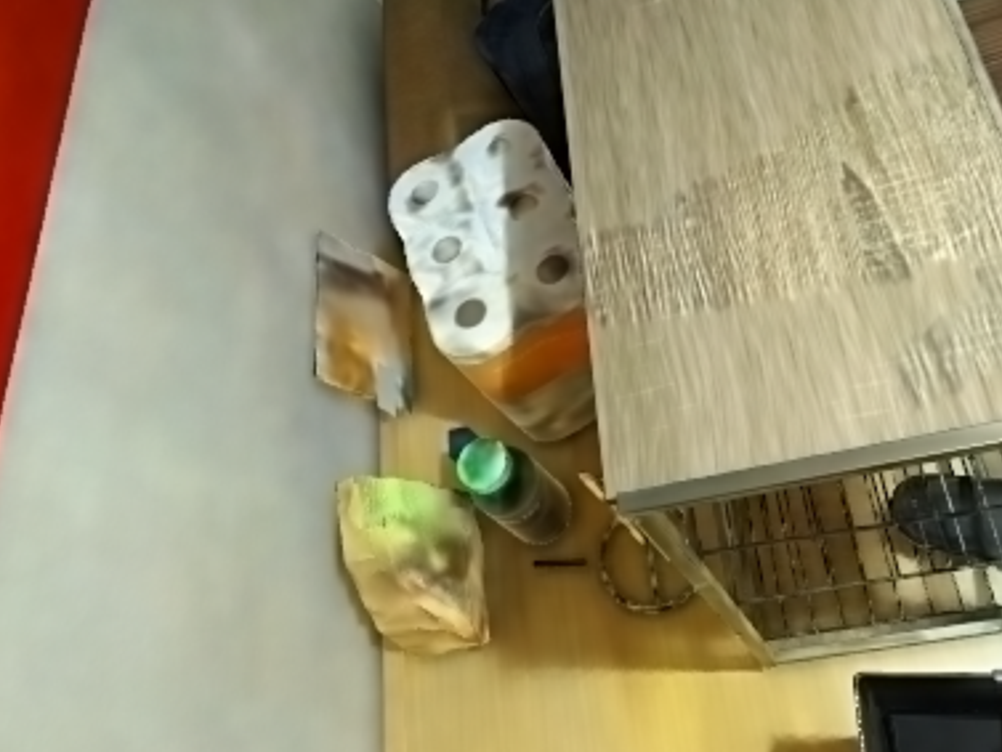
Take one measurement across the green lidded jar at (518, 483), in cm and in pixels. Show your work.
Physical span ≈ 8.7 cm
Edges: (487, 515), (539, 464)
Span in the image = sqrt((539 - 487)^2 + (515 - 464)^2) = 73 px
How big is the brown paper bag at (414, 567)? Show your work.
Physical span ≈ 23.1 cm
Edges: (404, 481), (426, 656)
Span in the image = sqrt((426 - 404)^2 + (656 - 481)^2) = 176 px
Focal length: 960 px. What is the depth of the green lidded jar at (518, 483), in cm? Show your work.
Distance = focal length * physical span / span in the image = 960 * 8.7 / 73 = 114.4 cm
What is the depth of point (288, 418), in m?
1.220
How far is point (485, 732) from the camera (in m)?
1.171
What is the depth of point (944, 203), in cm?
63.8
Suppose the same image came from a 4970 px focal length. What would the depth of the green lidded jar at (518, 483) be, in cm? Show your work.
Distance = focal length * physical span / span in the image = 4970 * 8.7 / 73 = 592.3 cm
